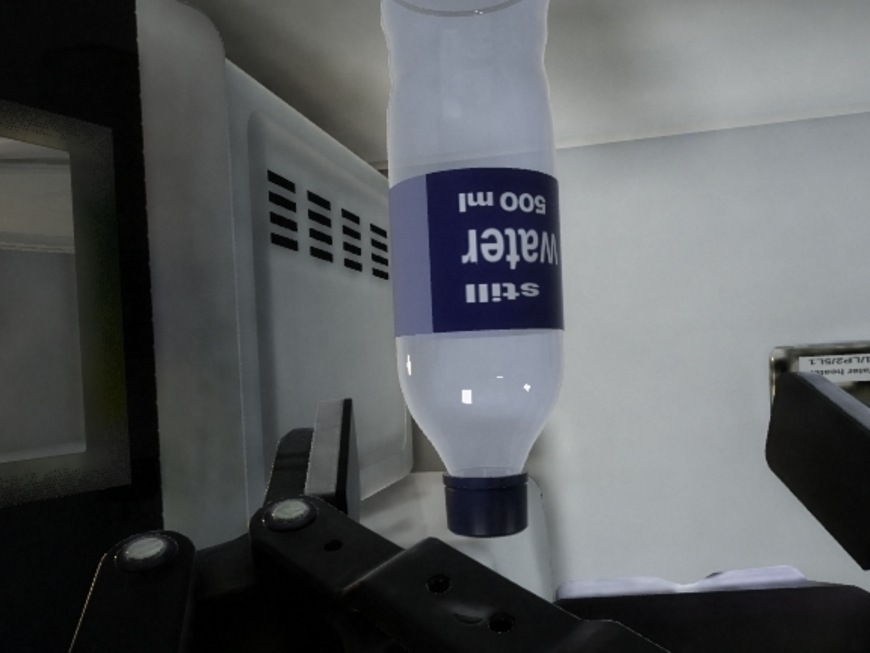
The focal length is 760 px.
In the approach direction, what's the distance between the fingertips and the water bottle at 452,132?
=> About 109mm, forward only.
In the approach direction, what's the distance between the fingertips and point 526,225?
=> About 99mm, forward only.
In the approach direction, what's the distance between the fingertips and point 568,204?
=> About 417mm, forward only.
